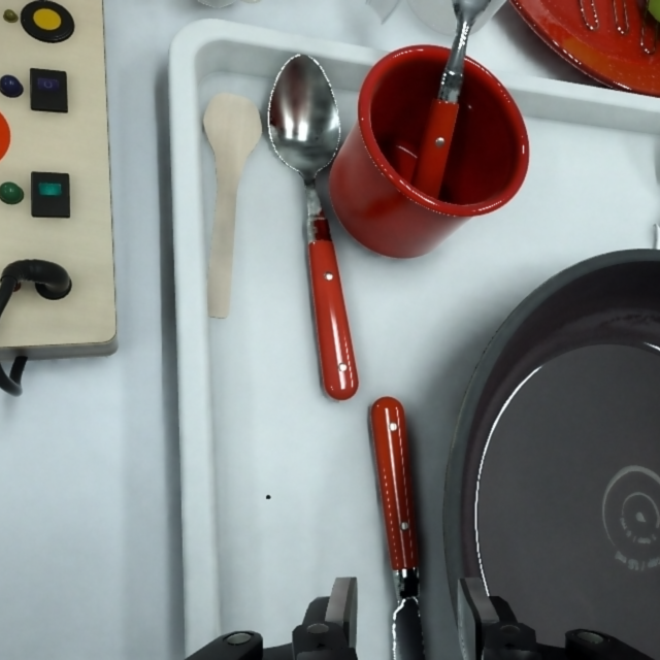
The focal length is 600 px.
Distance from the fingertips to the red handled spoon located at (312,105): 27.2 cm.
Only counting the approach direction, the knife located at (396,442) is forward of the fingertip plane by 12.0 cm.
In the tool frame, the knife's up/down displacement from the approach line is 3.8 cm up.
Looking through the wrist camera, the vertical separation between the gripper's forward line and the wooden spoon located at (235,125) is 21.3 cm up.
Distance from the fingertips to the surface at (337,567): 11.4 cm.
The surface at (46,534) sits 17.0 cm from the gripper's fingertips.
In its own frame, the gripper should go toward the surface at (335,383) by 3.3 cm to the left and 6.9 cm up.
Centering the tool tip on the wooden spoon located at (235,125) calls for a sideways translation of 9.2 cm to the left.
